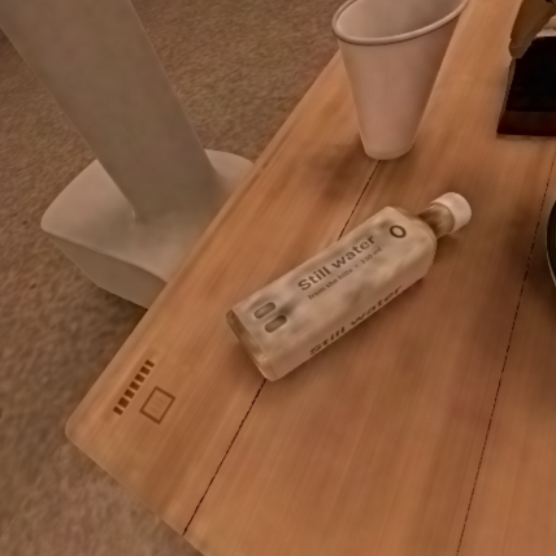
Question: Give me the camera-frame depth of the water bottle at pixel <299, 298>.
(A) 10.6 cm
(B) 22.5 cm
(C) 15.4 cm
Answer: (B) 22.5 cm

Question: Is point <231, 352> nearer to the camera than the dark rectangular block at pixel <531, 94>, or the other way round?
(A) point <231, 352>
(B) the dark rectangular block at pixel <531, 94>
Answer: (A) point <231, 352>

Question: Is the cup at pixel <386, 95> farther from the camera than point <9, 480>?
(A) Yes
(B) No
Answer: (B) No

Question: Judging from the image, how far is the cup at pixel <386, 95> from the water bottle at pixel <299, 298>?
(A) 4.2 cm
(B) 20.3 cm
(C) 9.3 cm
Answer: (B) 20.3 cm

